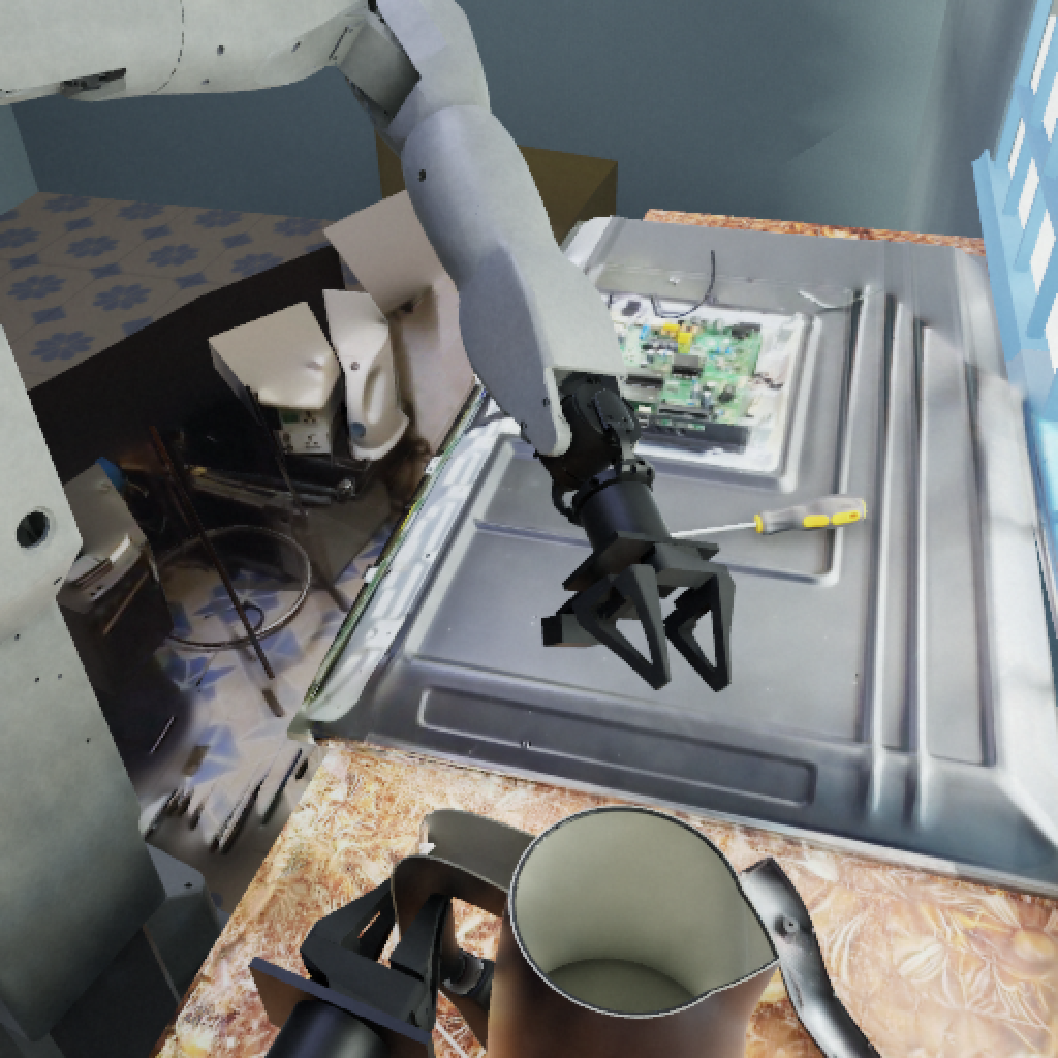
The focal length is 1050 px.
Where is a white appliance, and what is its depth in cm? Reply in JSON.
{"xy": [354, 344], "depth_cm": 248.9}
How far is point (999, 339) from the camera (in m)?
1.370
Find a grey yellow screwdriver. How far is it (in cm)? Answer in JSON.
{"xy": [800, 515], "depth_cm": 100.6}
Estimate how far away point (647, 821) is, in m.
0.585
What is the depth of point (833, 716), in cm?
85.2
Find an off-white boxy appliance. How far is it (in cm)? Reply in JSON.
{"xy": [286, 375], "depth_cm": 233.2}
